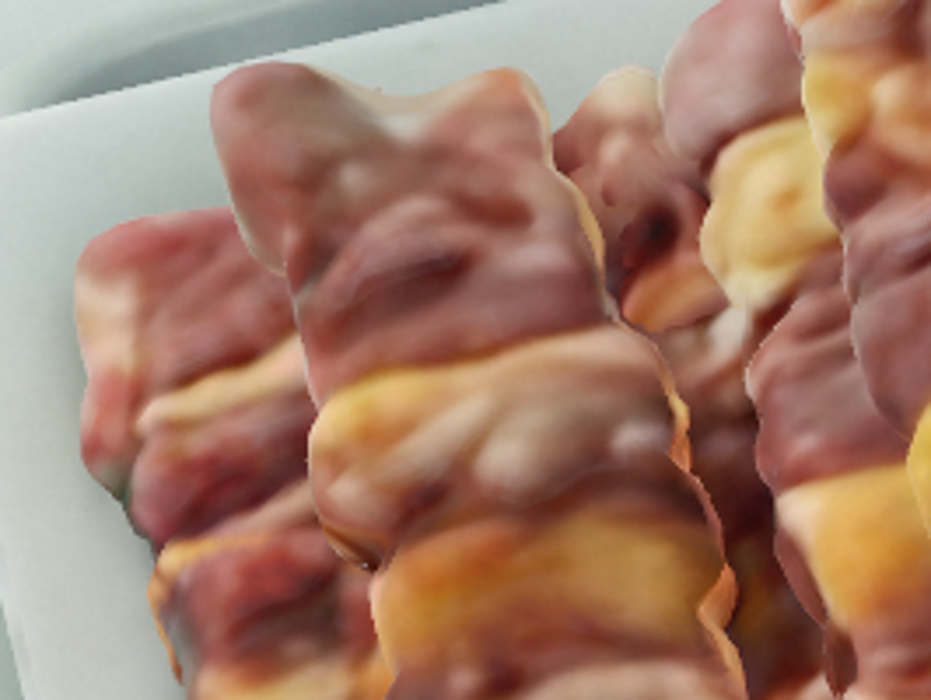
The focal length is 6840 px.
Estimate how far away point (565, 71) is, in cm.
106.0
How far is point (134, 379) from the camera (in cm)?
100.4
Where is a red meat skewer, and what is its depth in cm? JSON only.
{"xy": [512, 610], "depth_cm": 93.7}
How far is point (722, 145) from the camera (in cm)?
100.2
